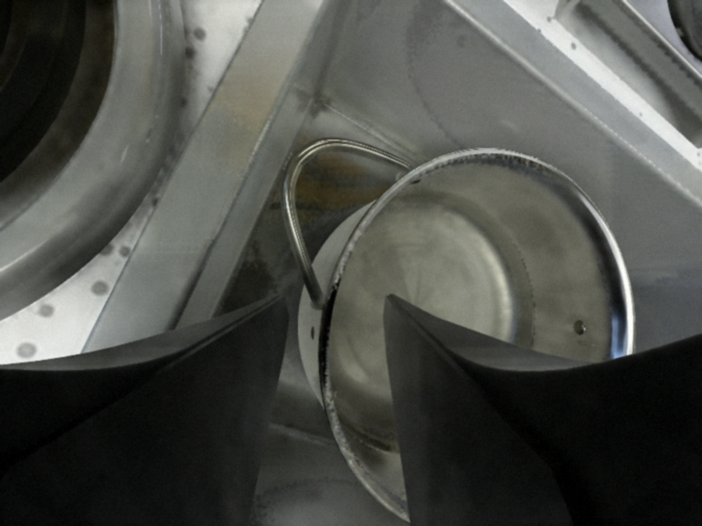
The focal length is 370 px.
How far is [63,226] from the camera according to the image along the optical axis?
0.069 meters

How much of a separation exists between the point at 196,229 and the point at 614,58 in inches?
6.07

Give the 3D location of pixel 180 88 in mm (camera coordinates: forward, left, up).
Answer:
(85, 39, 40)

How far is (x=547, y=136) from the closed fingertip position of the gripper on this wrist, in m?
0.106

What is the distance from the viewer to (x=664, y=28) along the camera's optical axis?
0.122m

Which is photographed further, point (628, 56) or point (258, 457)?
point (628, 56)

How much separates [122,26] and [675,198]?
19.6 cm

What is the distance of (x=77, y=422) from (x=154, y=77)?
0.228 feet

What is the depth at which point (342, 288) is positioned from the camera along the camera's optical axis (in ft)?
0.555

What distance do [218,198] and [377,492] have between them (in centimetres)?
9.3

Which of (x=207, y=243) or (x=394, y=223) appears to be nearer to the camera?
(x=207, y=243)

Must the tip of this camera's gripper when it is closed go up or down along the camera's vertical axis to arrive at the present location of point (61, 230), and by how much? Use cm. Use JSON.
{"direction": "up", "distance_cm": 1.9}

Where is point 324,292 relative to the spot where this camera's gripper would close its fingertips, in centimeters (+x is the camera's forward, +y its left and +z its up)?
(0.1, 0.4, 0.4)

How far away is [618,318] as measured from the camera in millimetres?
150

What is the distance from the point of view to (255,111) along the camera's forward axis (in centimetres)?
9.1

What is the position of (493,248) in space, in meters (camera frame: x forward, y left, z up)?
(0.194, -0.074, 0.007)

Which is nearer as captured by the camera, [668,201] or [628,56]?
[628,56]

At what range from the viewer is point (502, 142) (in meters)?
0.156

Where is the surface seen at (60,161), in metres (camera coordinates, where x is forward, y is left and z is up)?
(0.074, 0.058, 0.020)

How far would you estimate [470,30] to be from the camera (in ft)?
0.381

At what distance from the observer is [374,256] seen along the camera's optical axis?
17.5 cm

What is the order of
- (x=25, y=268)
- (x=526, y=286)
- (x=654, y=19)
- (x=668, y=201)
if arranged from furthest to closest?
(x=526, y=286), (x=668, y=201), (x=654, y=19), (x=25, y=268)

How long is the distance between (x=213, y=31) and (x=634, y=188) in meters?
0.167

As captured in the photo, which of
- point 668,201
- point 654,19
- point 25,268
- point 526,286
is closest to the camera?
point 25,268

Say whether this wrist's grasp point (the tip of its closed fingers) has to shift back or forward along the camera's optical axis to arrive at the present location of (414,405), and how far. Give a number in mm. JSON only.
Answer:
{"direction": "back", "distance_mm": 45}

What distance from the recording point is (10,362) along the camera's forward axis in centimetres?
7.6

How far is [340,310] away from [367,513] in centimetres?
7.7
